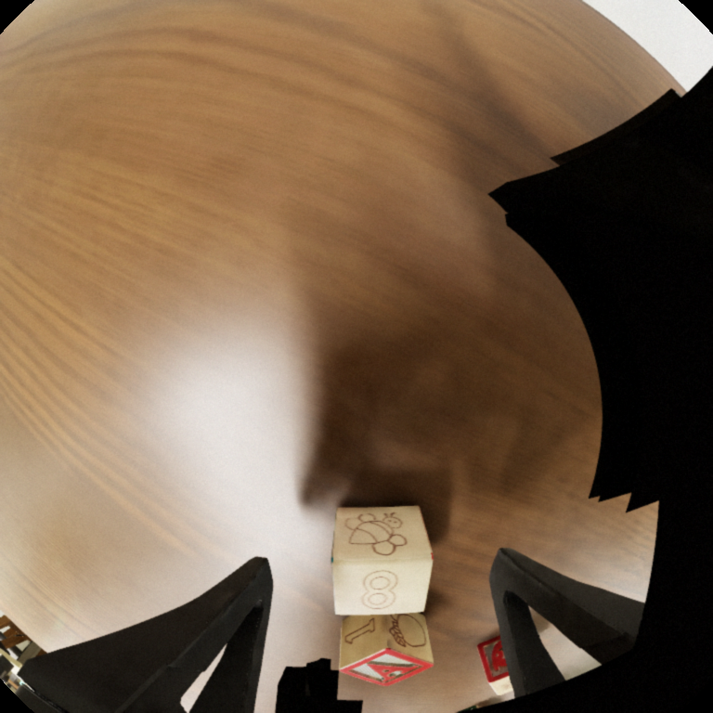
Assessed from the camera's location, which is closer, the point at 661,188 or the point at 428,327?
the point at 661,188

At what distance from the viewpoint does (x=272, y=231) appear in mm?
98

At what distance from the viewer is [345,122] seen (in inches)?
3.61

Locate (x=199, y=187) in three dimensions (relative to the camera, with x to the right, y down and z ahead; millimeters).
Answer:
(-54, -58, 95)

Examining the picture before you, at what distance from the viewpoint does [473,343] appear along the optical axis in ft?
0.34

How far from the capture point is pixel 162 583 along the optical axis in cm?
12.4

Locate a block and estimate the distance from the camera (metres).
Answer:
(391,546), 0.089 metres

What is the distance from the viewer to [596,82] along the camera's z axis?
0.08m

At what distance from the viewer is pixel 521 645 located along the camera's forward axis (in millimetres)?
60

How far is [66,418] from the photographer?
10.9 cm

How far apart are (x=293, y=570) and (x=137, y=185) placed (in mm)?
167

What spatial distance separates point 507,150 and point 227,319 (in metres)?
0.11

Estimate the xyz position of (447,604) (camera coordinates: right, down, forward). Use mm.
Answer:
(44, 119, 123)

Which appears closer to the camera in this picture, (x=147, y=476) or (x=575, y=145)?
(x=575, y=145)

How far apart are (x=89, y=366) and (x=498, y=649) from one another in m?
0.25

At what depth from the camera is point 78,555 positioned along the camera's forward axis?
0.12m

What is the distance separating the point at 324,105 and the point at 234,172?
0.04 m
